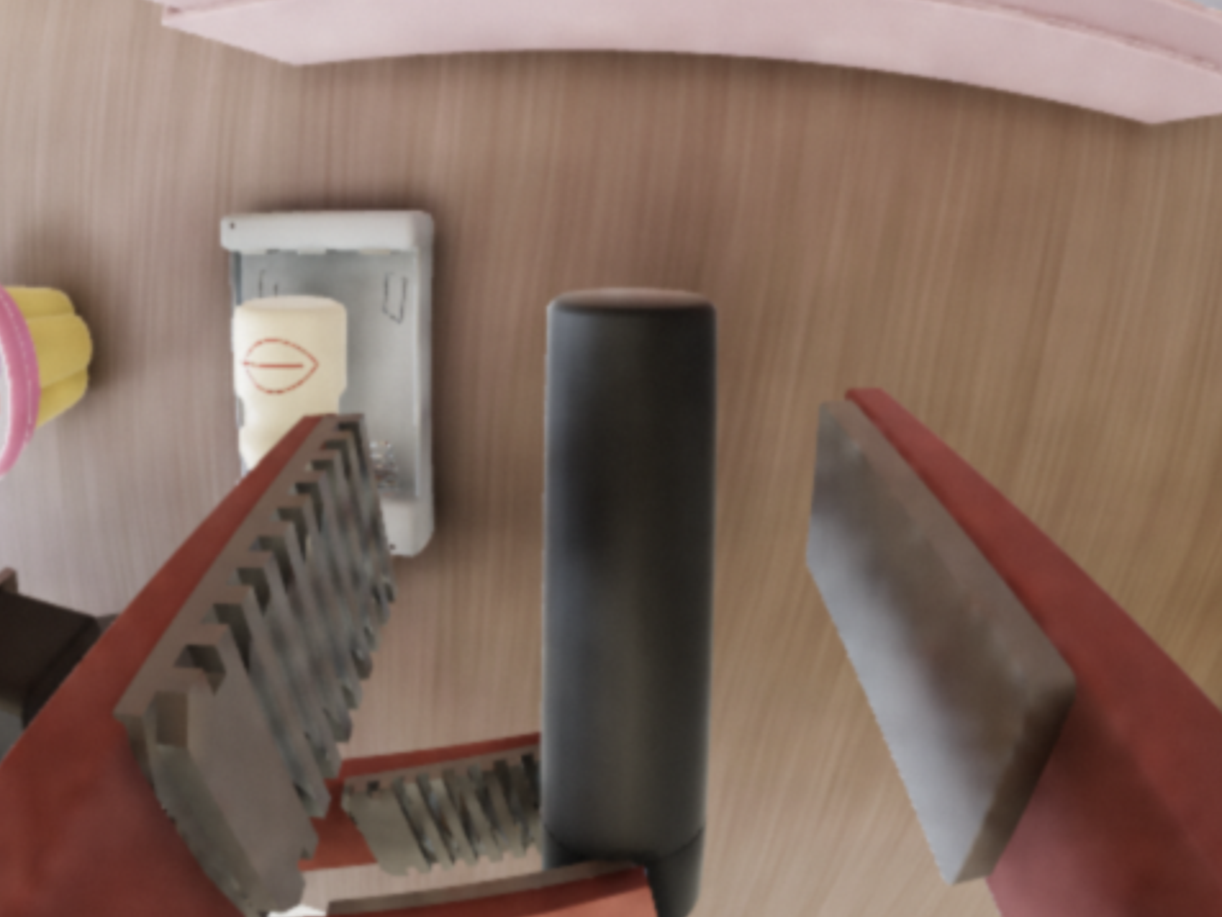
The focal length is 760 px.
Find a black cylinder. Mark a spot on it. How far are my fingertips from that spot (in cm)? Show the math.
Where the fingertips would meet: at (596, 495), depth ~ 7.3 cm
Black cylinder: at (614, 782), depth ~ 7.9 cm
Ahead = object depth - fingertip depth = 7.9 - 7.3 = 0.6 cm
Right of the fingertips ~ 0.2 cm
Down from the fingertips ~ 3.3 cm
Straight-line distance = sqrt(ahead**2 + right**2 + down**2) = sqrt(0.6**2 + 0.2**2 + 3.3**2) = 3.4 cm
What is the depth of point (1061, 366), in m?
0.149
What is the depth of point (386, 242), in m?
0.146
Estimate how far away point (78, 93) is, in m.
0.158
